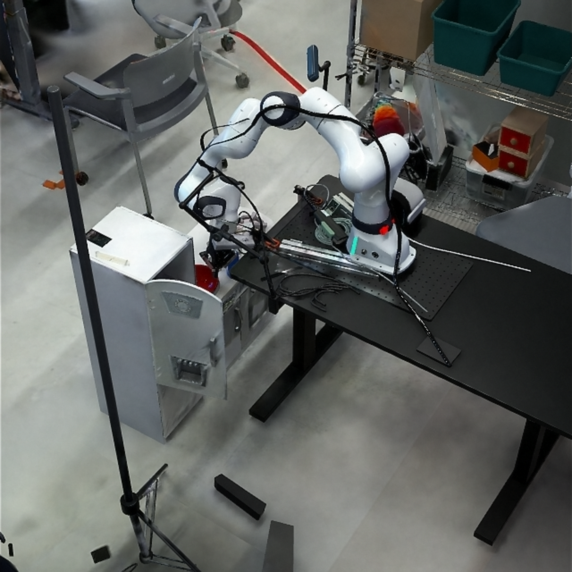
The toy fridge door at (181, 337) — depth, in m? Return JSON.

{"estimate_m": 3.38}

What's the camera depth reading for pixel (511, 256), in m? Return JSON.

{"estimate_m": 3.46}

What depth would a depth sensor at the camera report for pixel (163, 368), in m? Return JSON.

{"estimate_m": 3.52}

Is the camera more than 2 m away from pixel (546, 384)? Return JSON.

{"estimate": true}

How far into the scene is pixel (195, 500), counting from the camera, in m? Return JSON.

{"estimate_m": 3.67}

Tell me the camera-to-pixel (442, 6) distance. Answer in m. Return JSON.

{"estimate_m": 4.16}

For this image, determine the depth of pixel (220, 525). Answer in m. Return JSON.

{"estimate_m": 3.60}

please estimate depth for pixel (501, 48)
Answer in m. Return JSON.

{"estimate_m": 4.08}

